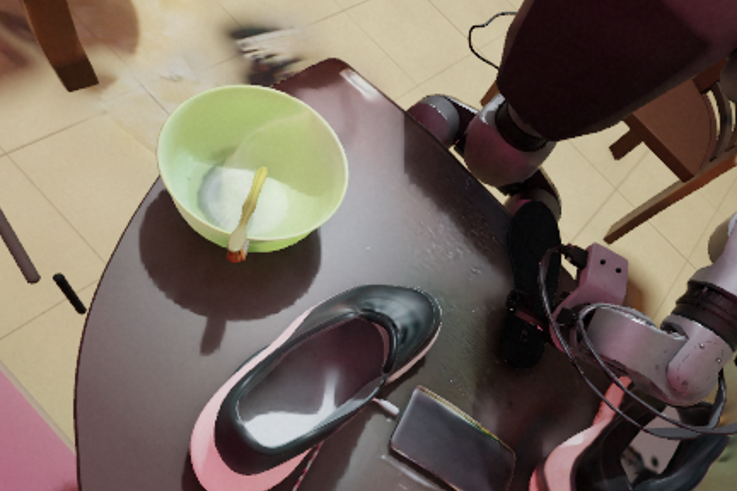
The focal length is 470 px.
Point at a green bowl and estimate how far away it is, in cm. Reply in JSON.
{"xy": [232, 132], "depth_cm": 55.1}
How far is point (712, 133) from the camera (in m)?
1.580
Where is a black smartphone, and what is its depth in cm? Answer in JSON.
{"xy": [463, 447], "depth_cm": 52.1}
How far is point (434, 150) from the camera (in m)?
0.687
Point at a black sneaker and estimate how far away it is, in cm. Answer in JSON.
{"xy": [326, 350], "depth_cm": 48.6}
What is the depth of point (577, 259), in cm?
49.9
